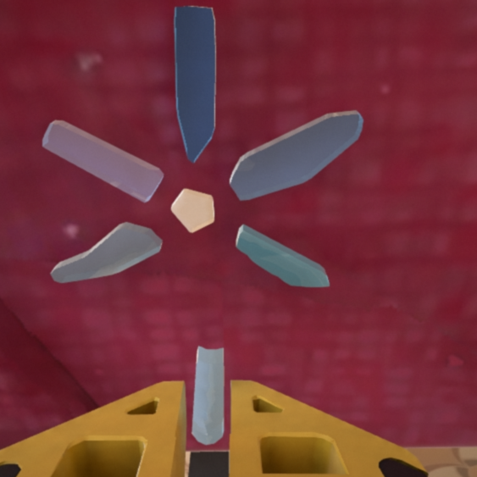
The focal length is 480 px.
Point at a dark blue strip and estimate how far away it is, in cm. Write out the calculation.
Position in the image: (197, 76)
Edges: (194, 6), (198, 157)
Apparent size = sqrt((198 - 194)^2 + (157 - 6)^2) = 151 px
Real size ≈ 3.0 cm
Distance from the camera = focal length * real size / apparent size = 480 * 3.0 / 151 = 9.5 cm
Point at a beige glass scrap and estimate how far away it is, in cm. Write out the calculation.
Position in the image: (190, 206)
Edges: (181, 192), (209, 224)
Apparent size = sqrt((209 - 181)^2 + (224 - 192)^2) = 43 px
Real size ≈ 1.0 cm
Distance from the camera = focal length * real size / apparent size = 480 * 1.0 / 43 = 11.2 cm
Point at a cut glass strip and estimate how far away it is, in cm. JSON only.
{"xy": [211, 430], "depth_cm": 9.1}
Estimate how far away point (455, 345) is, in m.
0.136
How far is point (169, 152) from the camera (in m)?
0.111
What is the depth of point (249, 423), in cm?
7.4
